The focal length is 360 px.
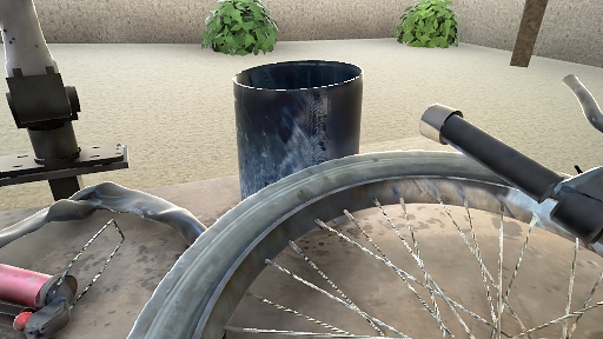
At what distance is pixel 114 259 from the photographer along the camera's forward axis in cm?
41.3

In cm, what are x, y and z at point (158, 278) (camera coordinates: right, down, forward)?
(-15.3, 11.7, 38.8)

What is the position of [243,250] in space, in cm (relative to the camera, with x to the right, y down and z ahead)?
(-4.6, 6.4, 28.8)

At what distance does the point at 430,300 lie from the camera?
370 mm

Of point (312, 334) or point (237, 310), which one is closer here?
point (312, 334)

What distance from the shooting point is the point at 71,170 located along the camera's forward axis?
1.960 feet

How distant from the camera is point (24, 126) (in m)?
0.556

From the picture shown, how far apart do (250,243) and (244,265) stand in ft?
0.069

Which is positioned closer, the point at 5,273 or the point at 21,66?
the point at 5,273

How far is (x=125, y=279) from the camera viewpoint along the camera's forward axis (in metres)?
0.386

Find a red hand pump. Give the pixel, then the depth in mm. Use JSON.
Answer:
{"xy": [44, 298], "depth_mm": 328}

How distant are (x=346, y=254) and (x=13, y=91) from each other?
0.513 m

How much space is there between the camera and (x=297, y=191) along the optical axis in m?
0.336

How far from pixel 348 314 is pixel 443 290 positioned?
111mm

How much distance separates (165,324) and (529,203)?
0.333 metres

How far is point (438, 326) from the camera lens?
34.2 cm

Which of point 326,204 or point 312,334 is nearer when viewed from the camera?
point 312,334

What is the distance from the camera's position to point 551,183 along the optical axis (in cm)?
23.2
